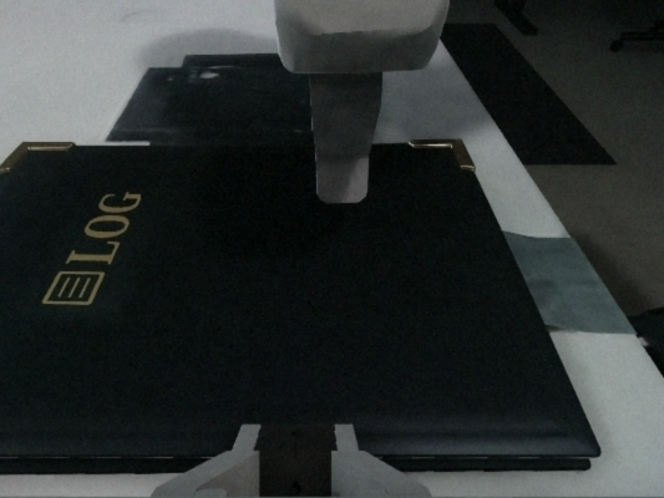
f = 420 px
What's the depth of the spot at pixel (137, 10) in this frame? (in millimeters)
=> Relative to the camera, the spot at pixel (137, 10) sits at a depth of 404 mm.
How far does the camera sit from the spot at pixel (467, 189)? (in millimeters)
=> The spot at pixel (467, 189) is at a depth of 193 mm.
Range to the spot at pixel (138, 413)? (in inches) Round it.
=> Seen from the camera, the spot at pixel (138, 413) lies at a depth of 5 in.
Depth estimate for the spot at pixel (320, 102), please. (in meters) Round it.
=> The camera is separated from the spot at pixel (320, 102) by 0.12 m.
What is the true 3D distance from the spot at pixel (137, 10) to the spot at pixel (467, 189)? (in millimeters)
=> The spot at pixel (467, 189) lies at a distance from the spot at pixel (137, 10) of about 389 mm.
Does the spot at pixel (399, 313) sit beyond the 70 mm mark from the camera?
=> yes
